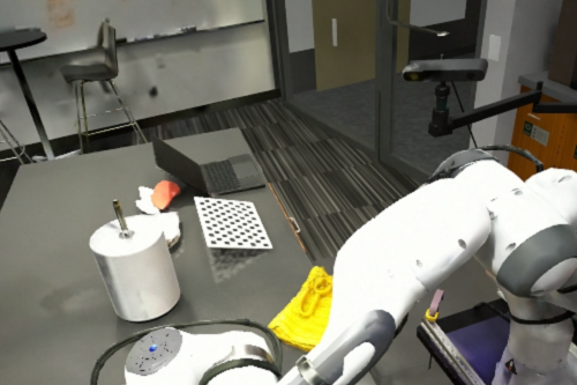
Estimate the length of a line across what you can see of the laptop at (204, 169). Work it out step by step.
Real size ≈ 38.9 cm
Endpoints: (154, 160), (263, 180)
Apparent size = √((263 − 154)² + (180 − 160)²) = 111 px
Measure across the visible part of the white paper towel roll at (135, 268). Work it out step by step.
Real size ≈ 16.3 cm
Endpoints: (102, 278), (170, 259)
Apparent size = √((170 − 102)² + (278 − 259)²) = 71 px
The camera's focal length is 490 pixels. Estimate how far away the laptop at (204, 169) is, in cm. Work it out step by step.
Distance from the camera = focal length × real size ÷ apparent size = 490 × 38.9 ÷ 111 = 171.7 cm
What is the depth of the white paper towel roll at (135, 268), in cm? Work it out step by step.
Distance from the camera = focal length × real size ÷ apparent size = 490 × 16.3 ÷ 71 = 112.5 cm
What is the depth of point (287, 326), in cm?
117.3
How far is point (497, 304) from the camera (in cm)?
135.7
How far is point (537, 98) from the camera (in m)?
1.256
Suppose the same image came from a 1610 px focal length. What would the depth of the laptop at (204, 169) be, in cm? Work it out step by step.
Distance from the camera = focal length × real size ÷ apparent size = 1610 × 38.9 ÷ 111 = 564.2 cm
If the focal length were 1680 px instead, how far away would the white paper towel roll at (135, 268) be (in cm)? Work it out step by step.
Distance from the camera = focal length × real size ÷ apparent size = 1680 × 16.3 ÷ 71 = 385.7 cm
